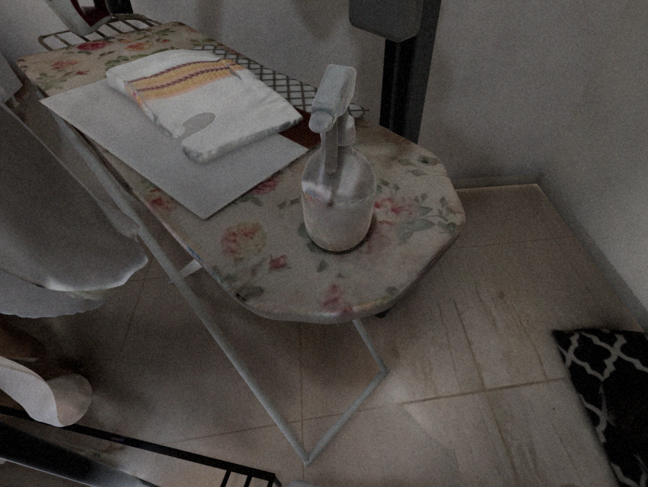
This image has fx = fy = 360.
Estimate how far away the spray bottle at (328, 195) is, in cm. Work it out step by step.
True size ≈ 7.6 cm
Opposite edges: (301, 190), (373, 203)
Size in pixels = √((373 - 301)² + (203 - 190)²) = 73 px
Distance from the camera = focal length · true size / size in pixels = 360 · 7.6 / 73 = 37.5 cm
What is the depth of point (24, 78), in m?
1.184
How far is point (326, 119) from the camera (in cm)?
25.8
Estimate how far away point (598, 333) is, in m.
1.358
